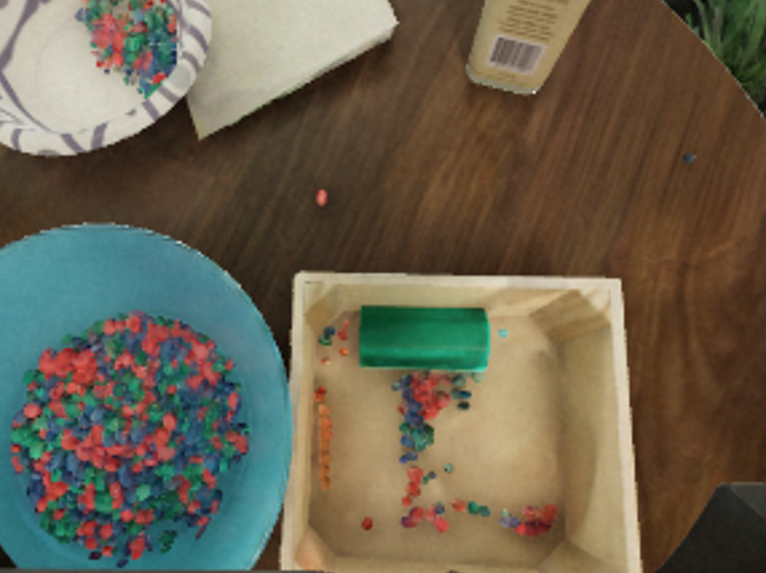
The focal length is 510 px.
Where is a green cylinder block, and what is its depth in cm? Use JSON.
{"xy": [443, 336], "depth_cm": 23.5}
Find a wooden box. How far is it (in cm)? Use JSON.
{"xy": [523, 405], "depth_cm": 25.3}
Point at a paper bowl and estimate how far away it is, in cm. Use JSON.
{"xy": [28, 54], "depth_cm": 31.4}
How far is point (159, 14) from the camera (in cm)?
30.0
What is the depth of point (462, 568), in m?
0.235
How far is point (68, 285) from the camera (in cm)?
24.6
